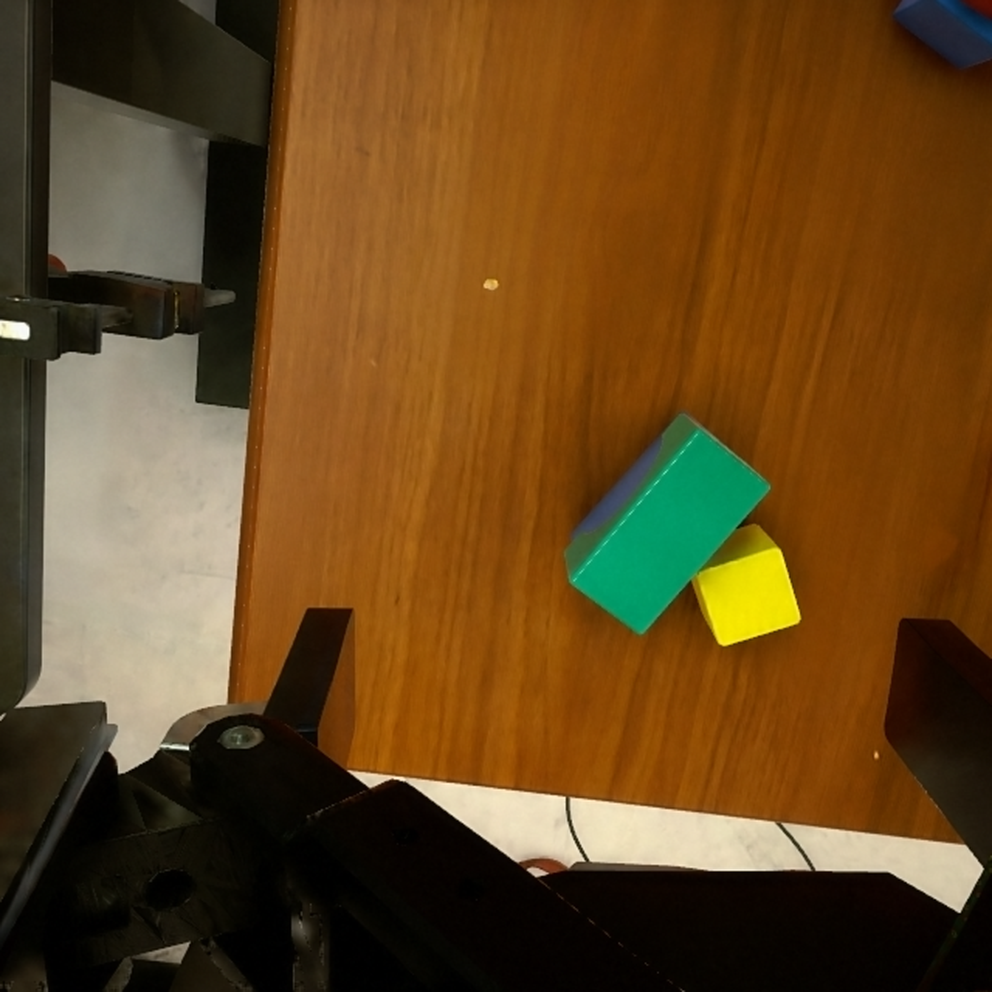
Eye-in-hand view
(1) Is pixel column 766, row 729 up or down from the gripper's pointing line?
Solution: down
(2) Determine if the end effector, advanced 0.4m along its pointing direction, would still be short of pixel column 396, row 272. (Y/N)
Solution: N
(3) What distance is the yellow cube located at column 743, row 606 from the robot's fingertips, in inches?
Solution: 7in
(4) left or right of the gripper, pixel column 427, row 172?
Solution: left
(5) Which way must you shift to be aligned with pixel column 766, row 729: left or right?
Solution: right
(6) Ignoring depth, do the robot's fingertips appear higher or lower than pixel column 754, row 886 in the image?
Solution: higher
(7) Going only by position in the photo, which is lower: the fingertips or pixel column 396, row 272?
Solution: the fingertips
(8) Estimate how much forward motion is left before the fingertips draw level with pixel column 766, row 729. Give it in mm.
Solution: 175mm
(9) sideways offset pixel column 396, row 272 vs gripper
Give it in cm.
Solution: left 5cm
